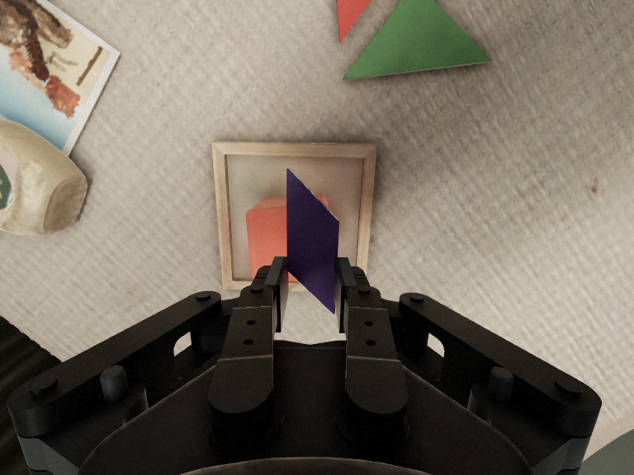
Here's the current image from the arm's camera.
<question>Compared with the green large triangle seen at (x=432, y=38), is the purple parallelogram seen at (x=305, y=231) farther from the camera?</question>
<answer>no</answer>
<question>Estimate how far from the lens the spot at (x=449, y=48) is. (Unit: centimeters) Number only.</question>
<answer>20.8</answer>
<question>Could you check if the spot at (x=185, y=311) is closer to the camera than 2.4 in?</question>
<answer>no</answer>
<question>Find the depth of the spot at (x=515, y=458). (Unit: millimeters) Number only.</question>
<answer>56</answer>
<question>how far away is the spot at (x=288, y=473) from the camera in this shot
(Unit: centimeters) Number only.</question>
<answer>2.7</answer>
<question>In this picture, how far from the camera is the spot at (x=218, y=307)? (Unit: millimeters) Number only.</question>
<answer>109</answer>
